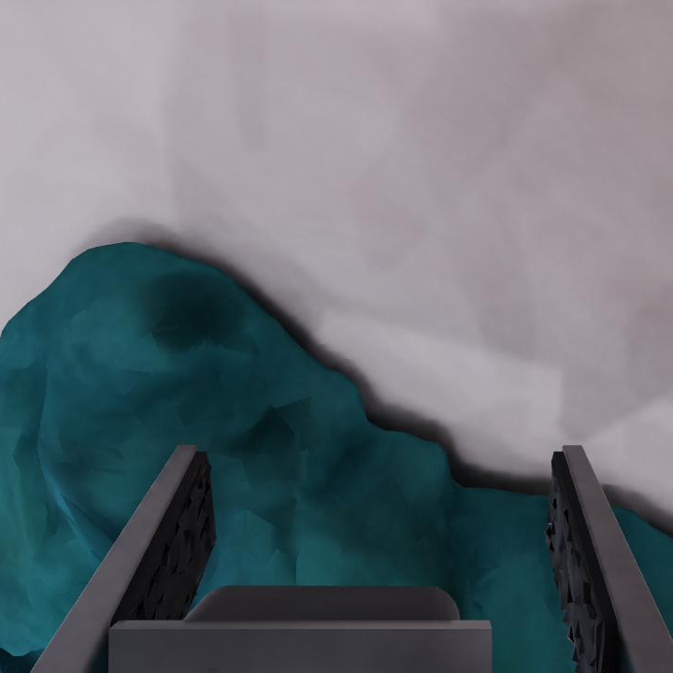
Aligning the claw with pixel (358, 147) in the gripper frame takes 1cm left and 7cm up.
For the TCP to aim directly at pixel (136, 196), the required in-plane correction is 7cm left and 5cm up.
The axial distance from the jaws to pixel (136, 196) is 7cm.
